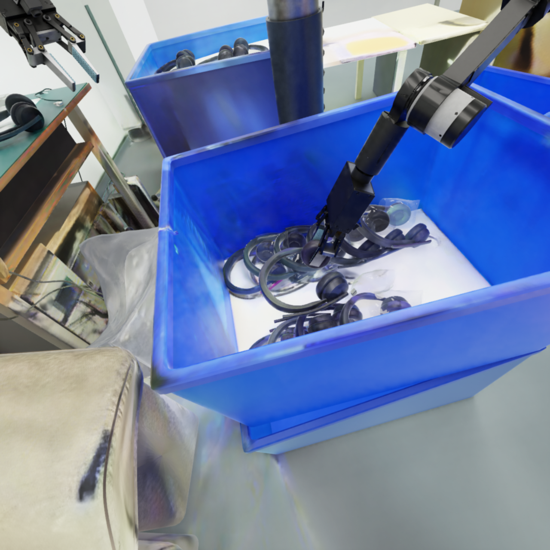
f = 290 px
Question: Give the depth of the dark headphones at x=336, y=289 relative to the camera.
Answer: The image puts the dark headphones at x=336, y=289 at a depth of 574 mm.

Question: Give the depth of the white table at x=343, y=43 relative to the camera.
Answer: The image puts the white table at x=343, y=43 at a depth of 1715 mm.

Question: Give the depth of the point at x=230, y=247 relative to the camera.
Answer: The image puts the point at x=230, y=247 at a depth of 872 mm.

